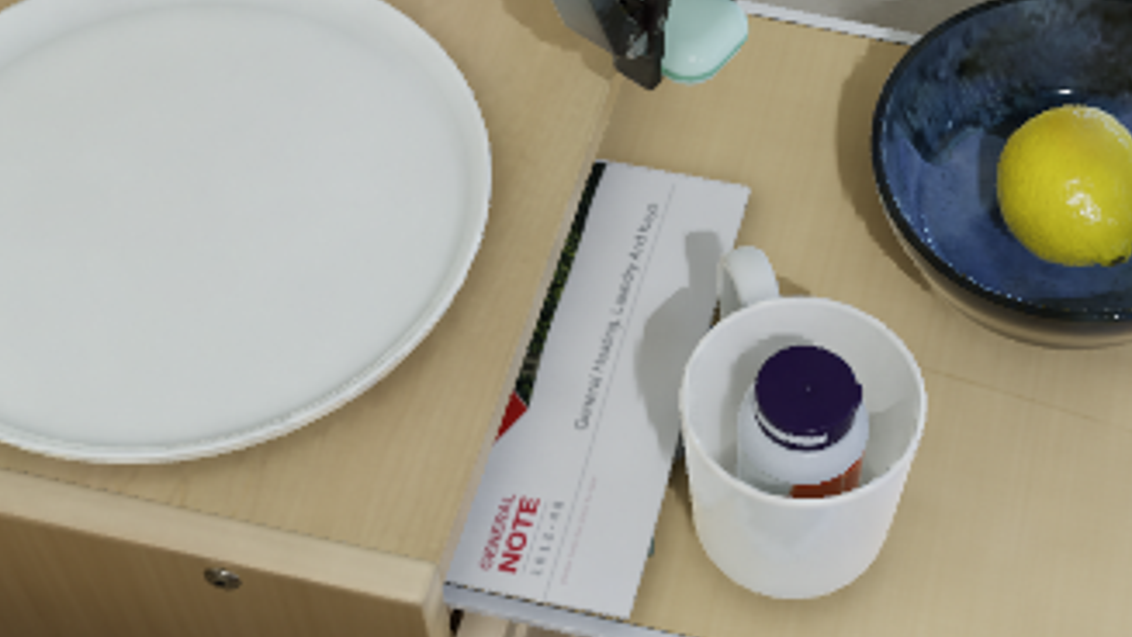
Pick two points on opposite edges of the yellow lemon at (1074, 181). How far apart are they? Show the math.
Actual size: about 6.9 cm
Endpoints: (1074, 107), (1074, 265)
Apparent size = 265 - 107 = 158 px
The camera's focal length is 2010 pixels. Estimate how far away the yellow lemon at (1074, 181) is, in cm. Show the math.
Depth = focal length * actual size / apparent size = 2010 * 6.9 / 158 = 87.8 cm
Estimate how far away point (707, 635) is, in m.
0.798
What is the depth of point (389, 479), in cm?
78.9
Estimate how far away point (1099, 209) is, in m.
0.862
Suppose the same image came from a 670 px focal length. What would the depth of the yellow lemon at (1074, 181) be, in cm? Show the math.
Depth = focal length * actual size / apparent size = 670 * 6.9 / 158 = 29.3 cm
